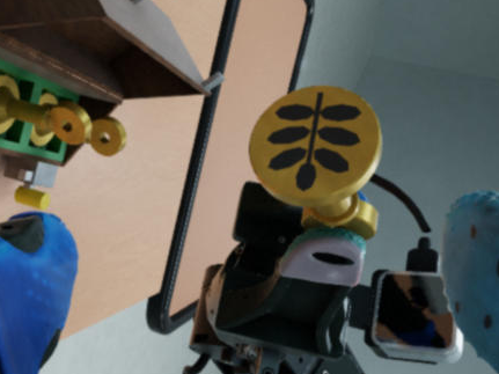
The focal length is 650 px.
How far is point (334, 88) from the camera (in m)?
0.203
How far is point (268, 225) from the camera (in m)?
0.317
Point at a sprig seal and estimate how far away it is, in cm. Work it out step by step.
Location: (298, 154)
Opposite edges: (250, 157), (377, 164)
Size in pixels = sqrt((377 - 250)**2 + (164 - 157)**2) = 127 px
Real size ~ 3.8 cm
Distance from the camera = focal length * real size / size in pixels = 650 * 3.8 / 127 = 19.4 cm
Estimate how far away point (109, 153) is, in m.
0.468
